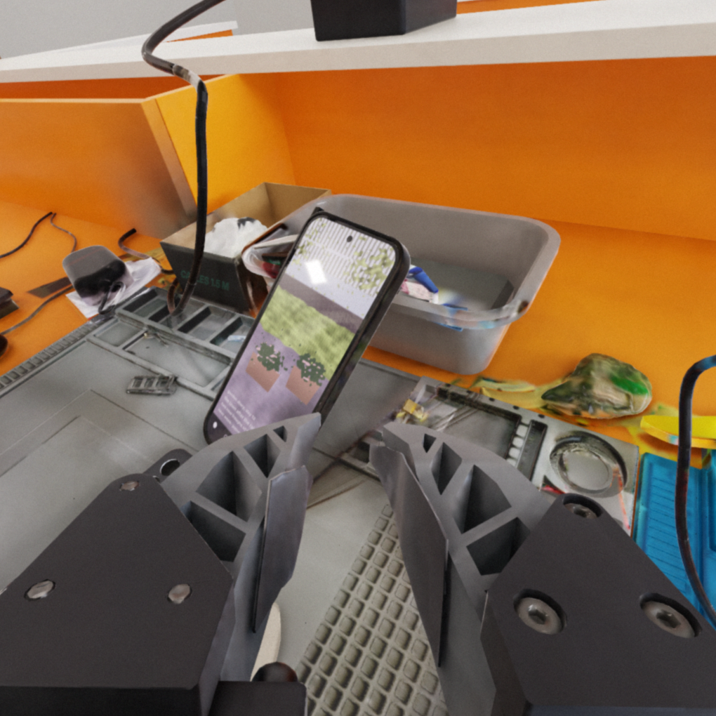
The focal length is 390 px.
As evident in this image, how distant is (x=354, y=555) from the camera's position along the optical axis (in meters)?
0.199

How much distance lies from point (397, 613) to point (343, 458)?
85mm

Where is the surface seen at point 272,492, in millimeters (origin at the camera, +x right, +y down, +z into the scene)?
(-14, 23, 66)

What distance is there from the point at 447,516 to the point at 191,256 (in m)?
0.341

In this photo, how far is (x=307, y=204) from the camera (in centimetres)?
37.0

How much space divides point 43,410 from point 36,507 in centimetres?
9.0

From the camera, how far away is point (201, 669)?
0.120 ft

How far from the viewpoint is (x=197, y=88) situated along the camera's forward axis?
209mm

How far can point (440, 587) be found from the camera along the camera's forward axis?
0.062m

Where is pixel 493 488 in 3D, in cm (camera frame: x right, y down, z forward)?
(2.8, 2.7, 8.1)

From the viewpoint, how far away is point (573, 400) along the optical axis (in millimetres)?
242

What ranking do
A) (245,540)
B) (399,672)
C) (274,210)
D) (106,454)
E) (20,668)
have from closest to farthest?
(20,668)
(245,540)
(399,672)
(106,454)
(274,210)

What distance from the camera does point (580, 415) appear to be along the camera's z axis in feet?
0.783

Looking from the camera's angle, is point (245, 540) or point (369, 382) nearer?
point (245, 540)

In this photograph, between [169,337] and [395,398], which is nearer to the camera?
[395,398]

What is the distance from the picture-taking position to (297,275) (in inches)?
9.20

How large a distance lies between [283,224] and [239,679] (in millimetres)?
334
